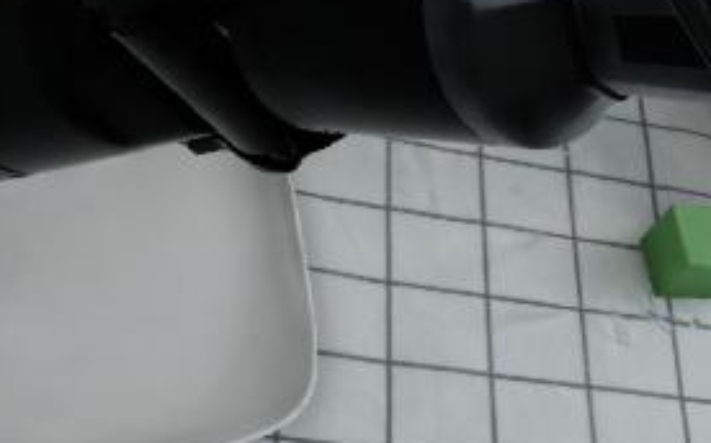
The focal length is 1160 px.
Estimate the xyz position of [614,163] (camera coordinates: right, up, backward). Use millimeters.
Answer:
(134, 30, -592)

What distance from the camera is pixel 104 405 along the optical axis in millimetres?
447

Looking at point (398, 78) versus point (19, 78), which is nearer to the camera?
point (398, 78)

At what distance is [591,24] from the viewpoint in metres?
0.197

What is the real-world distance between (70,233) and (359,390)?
135 mm

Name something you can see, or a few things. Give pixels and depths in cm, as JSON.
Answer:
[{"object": "green cube block", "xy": [694, 245], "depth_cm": 53.3}]

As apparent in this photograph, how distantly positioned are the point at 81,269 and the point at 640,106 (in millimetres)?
311

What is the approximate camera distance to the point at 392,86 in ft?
0.731

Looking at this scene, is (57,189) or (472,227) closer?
(57,189)

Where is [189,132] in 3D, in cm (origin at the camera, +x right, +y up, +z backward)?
(-4.2, 2.2, -29.7)

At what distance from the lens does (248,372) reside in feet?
1.521

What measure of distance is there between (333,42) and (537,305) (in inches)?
12.87

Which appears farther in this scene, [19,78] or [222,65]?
[19,78]

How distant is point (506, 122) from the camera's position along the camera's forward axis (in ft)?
0.699

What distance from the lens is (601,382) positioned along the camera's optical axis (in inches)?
20.52

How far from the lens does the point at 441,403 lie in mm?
494

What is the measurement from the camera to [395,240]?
530 millimetres

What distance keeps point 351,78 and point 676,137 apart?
16.52 inches
